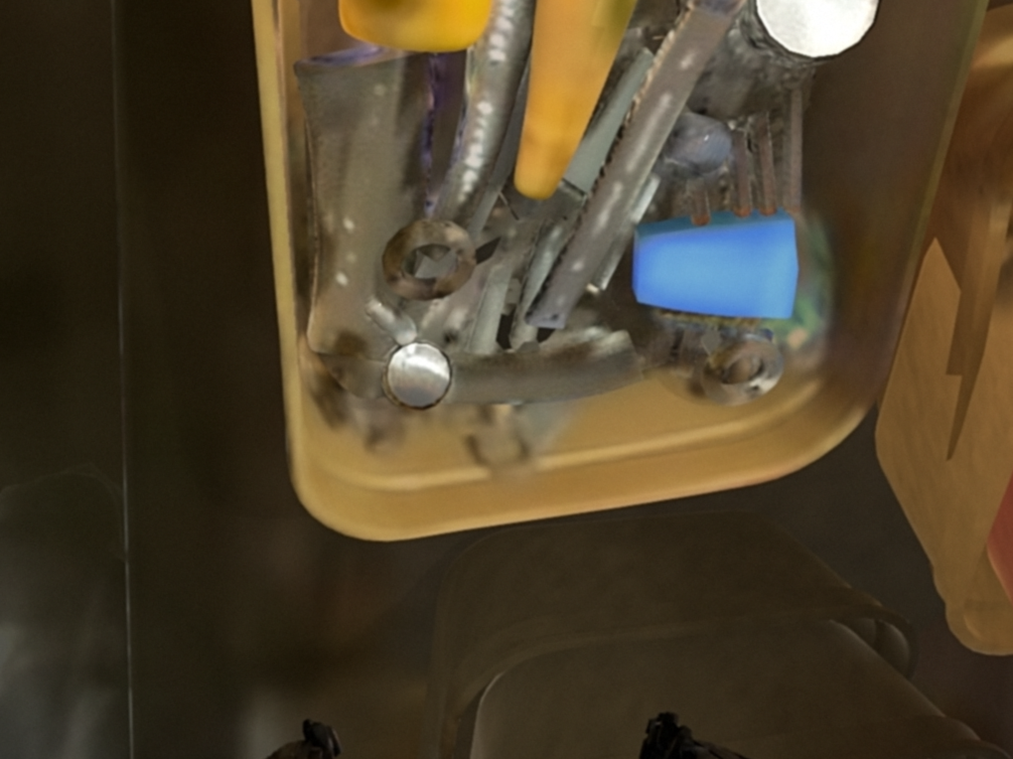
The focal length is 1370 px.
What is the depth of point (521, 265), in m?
0.343
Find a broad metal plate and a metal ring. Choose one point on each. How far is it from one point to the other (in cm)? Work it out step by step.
Broad metal plate: at (371, 118), depth ~ 30.0 cm
Metal ring: at (451, 231), depth ~ 31.2 cm
Offset across the image ~ 3.1 cm
Depth offset = 31.2 - 30.0 = 1.2 cm
Total distance = sqrt(offset across the image**2 + depth offset**2) = sqrt(3.1**2 + 1.2**2) = 3.3 cm
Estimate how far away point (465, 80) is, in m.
0.305
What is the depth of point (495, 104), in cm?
30.2
